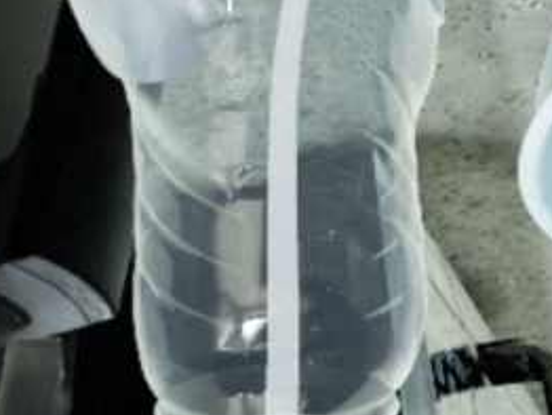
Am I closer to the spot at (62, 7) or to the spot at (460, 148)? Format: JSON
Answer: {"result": "spot at (62, 7)"}
